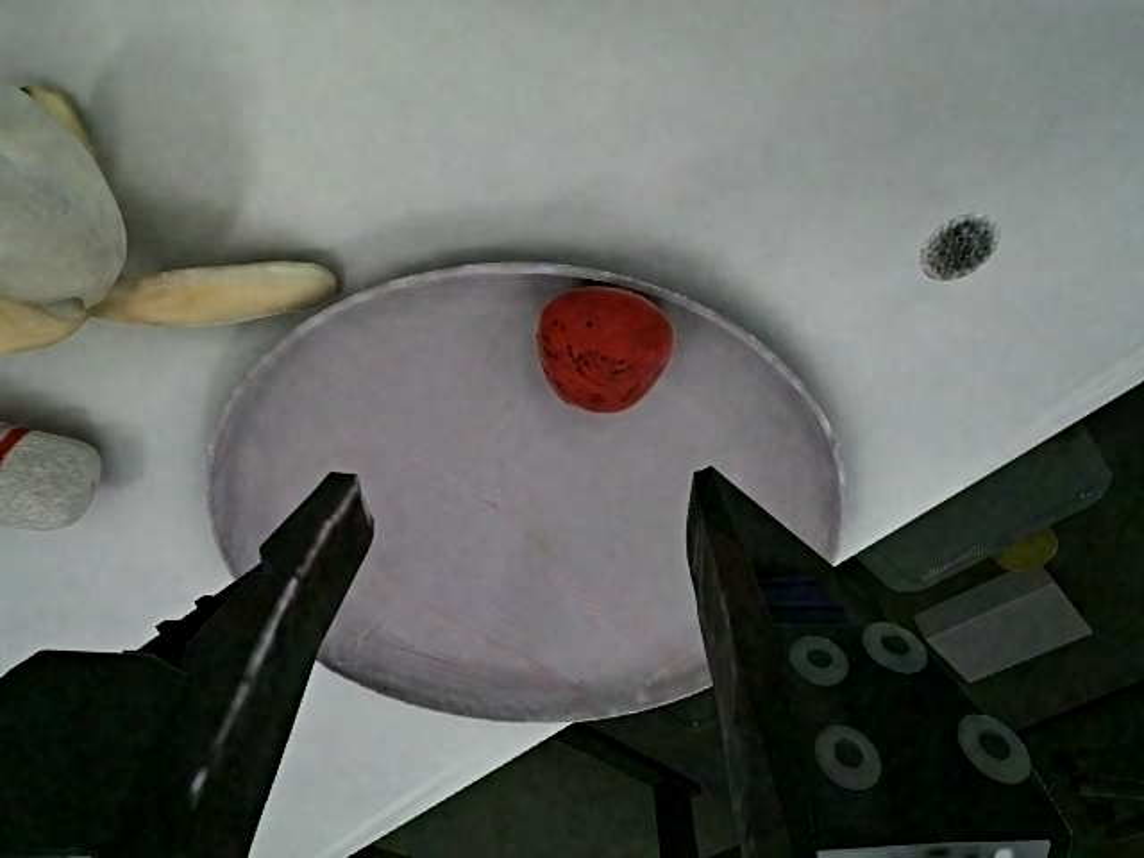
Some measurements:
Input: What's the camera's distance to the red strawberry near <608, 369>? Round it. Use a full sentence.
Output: The estimated depth of the red strawberry near <608, 369> from the camera is 19 centimetres.
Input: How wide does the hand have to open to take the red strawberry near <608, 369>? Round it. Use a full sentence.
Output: The red strawberry near <608, 369> measures 4 centimetres across.
